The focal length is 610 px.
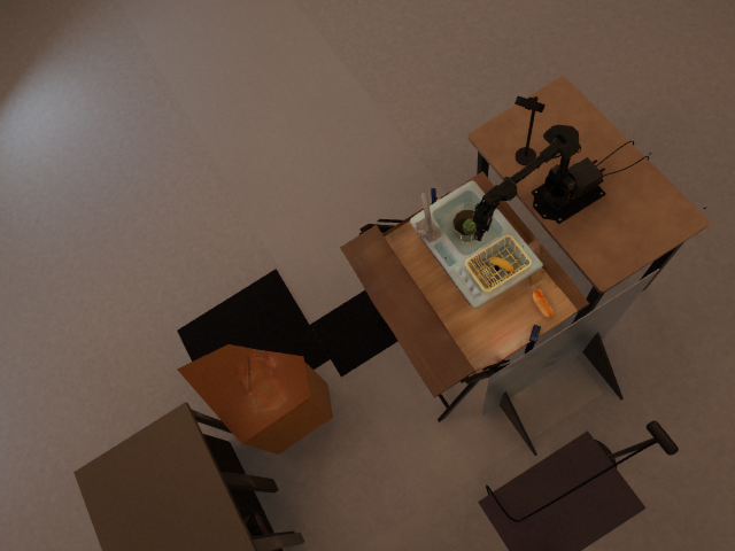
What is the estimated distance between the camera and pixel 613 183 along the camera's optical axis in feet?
7.311

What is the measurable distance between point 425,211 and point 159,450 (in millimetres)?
1218

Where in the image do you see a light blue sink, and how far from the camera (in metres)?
(454, 254), 2.056 metres

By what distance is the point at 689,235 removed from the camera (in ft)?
6.961

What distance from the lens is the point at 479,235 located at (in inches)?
76.32

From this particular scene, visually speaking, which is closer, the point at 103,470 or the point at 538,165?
the point at 538,165

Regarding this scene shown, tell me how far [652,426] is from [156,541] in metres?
1.546

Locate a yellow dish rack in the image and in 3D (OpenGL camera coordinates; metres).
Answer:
[484, 284], at (0.382, -0.028, -2.038)

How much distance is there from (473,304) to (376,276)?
33.6cm

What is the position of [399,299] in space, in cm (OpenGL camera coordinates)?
(10.4, -7.8, -203.2)

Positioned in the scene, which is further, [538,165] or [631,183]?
[631,183]

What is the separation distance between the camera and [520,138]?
7.699ft

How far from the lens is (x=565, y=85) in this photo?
7.873 ft

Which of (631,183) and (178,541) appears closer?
(178,541)

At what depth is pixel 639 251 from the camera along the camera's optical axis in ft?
6.977

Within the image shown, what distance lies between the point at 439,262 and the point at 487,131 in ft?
2.013

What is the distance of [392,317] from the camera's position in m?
2.013

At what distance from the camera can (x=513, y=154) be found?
7.634 feet

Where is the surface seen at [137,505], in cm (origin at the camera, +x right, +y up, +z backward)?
(-77.4, -77.5, -203.6)
